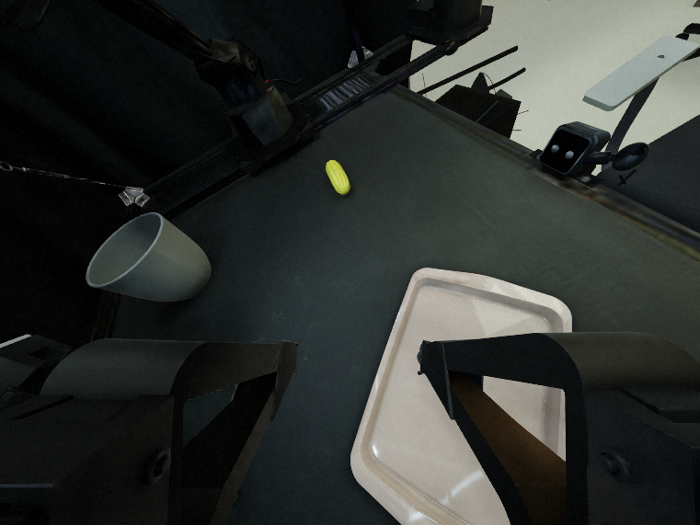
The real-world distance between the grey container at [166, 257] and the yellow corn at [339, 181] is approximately 277 millimetres.
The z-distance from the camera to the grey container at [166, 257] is 311 millimetres.
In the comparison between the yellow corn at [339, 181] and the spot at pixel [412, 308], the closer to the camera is the spot at pixel [412, 308].
